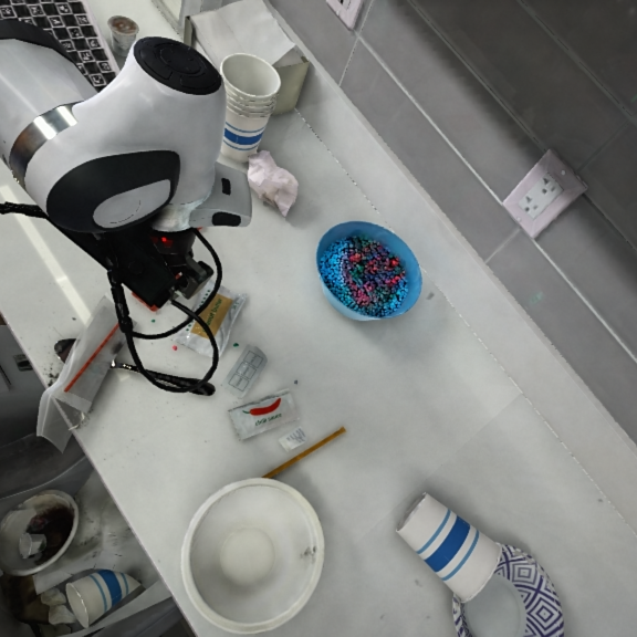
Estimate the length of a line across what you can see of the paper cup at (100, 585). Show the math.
True size ≈ 10.9 cm
Opposite edges: (71, 610), (118, 571)
Size in pixels = √((118 - 71)² + (610 - 571)²) = 61 px
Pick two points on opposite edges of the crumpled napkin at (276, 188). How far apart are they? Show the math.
True size ≈ 11.0 cm
Opposite edges: (247, 159), (292, 204)
Size in pixels = √((292 - 247)² + (204 - 159)²) = 64 px
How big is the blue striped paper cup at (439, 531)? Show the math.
True size ≈ 13.4 cm
Opposite edges: (412, 504), (488, 580)
Size in pixels = √((488 - 412)² + (580 - 504)²) = 107 px
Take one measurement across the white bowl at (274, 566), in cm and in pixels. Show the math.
True size ≈ 15.5 cm
Opposite edges: (180, 556), (324, 556)
Size in pixels = 324 - 180 = 144 px
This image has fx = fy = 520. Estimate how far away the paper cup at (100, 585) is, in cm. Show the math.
Depth = focal length × true size / size in pixels = 520 × 10.9 / 61 = 92.9 cm
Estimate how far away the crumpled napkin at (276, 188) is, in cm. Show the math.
Depth = focal length × true size / size in pixels = 520 × 11.0 / 64 = 89.4 cm
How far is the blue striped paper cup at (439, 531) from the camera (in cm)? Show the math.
Depth = focal length × true size / size in pixels = 520 × 13.4 / 107 = 65.1 cm
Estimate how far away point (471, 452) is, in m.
0.796
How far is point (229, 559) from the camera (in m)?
0.608
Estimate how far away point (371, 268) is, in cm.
83.1
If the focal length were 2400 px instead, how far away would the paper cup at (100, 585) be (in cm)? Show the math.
Depth = focal length × true size / size in pixels = 2400 × 10.9 / 61 = 428.9 cm
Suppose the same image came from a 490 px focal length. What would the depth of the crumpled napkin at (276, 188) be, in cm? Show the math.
Depth = focal length × true size / size in pixels = 490 × 11.0 / 64 = 84.2 cm
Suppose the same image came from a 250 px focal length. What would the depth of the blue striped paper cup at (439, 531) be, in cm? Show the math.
Depth = focal length × true size / size in pixels = 250 × 13.4 / 107 = 31.3 cm
